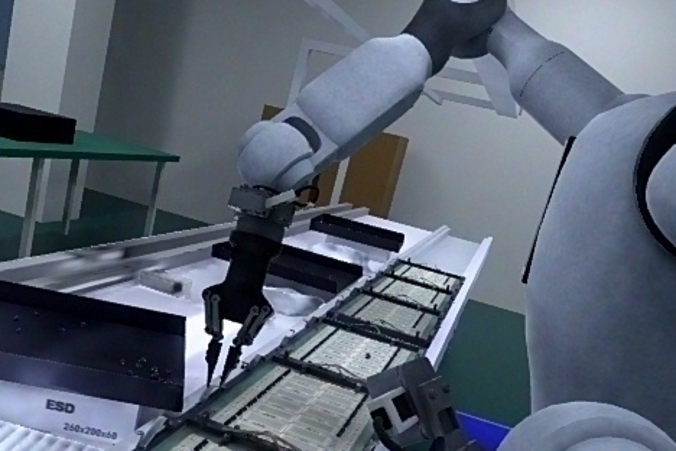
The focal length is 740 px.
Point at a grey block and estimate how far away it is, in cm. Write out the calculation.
Location: (181, 288)
Edge pixels: (140, 273), (190, 290)
Apparent size = √((190 - 140)² + (290 - 273)²) = 53 px
True size ≈ 12.9 cm
Distance from the camera = focal length × true size / apparent size = 740 × 12.9 / 53 = 180.1 cm
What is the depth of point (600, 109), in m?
0.864
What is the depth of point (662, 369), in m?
0.586
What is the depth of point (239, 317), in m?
0.926
